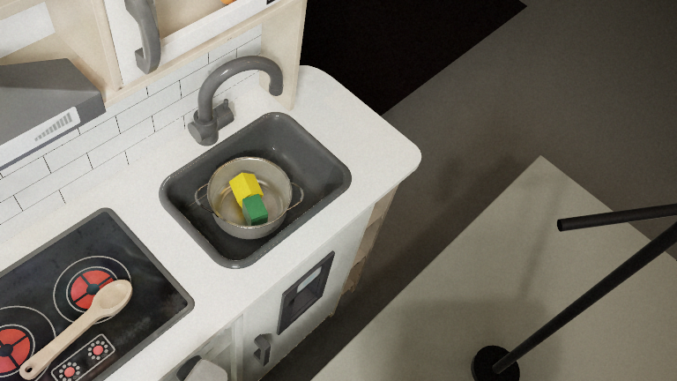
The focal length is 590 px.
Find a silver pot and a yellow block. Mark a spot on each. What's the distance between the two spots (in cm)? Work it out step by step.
Silver pot: pixel (225, 199), depth ~ 89.2 cm
Yellow block: pixel (249, 183), depth ~ 86.8 cm
Gap in the image plane ~ 4.6 cm
Depth gap = 89.2 - 86.8 = 2.4 cm
Distance = sqrt(gap in the image plane**2 + depth gap**2) = sqrt(4.6**2 + 2.4**2) = 5.2 cm
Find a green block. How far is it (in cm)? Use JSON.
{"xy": [256, 208], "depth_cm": 84.5}
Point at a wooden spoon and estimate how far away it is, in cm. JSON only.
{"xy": [115, 289], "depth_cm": 72.4}
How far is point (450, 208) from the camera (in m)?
1.540
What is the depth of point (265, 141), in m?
0.938
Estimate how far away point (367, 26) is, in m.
1.858
